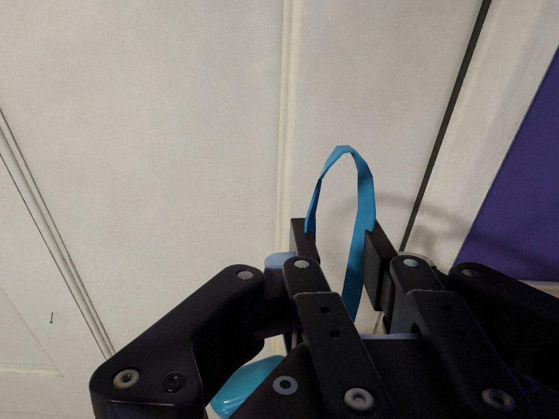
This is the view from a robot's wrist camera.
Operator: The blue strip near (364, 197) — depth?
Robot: about 15.7 cm
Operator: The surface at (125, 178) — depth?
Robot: about 40.5 cm
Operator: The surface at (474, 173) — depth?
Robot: about 35.8 cm
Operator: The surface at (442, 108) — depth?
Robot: about 33.4 cm
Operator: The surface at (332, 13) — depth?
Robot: about 28.7 cm
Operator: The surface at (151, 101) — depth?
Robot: about 34.7 cm
